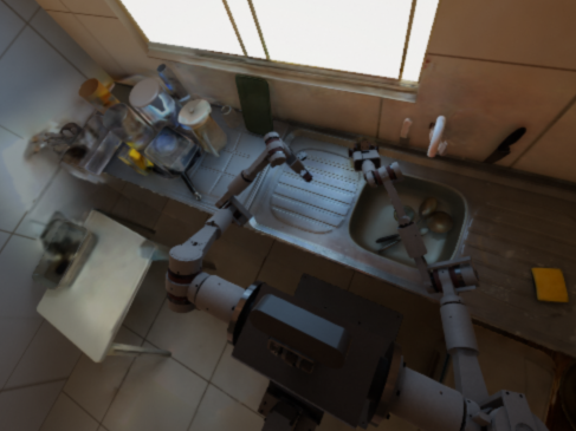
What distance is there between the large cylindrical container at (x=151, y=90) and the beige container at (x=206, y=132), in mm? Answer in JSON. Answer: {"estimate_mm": 376}
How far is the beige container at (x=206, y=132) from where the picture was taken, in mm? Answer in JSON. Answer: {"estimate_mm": 1315}
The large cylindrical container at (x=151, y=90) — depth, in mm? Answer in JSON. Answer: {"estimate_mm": 1389}
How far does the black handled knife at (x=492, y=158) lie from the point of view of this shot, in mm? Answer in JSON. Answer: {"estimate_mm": 1078}
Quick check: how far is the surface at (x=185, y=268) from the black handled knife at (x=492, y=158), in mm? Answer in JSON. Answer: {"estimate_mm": 1088}
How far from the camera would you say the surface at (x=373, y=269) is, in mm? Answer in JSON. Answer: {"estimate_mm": 1103}
